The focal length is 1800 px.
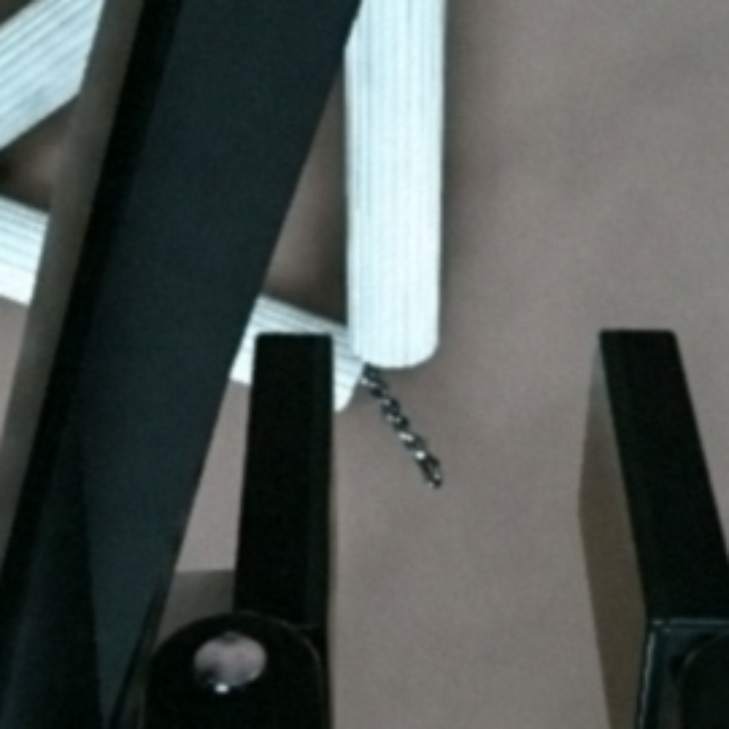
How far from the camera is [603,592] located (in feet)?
0.49

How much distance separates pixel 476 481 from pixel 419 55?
0.07 m

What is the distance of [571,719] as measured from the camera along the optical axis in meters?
0.26

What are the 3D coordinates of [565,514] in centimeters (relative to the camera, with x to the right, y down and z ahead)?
(2.7, 2.0, 23.8)

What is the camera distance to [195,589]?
5.21 inches

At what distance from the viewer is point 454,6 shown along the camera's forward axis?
0.645 feet

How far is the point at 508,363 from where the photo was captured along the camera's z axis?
22.4cm

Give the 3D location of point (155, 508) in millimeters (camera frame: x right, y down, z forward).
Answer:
(-5, 4, 45)

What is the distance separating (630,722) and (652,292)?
92mm

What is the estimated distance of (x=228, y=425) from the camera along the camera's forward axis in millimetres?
230

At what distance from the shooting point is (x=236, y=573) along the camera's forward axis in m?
0.13

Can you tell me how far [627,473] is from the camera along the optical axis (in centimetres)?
13.9

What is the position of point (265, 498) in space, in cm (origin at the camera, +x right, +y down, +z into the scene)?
(-0.7, 1.0, 13.6)

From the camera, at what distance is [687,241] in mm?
214

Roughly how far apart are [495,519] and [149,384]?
0.648 ft
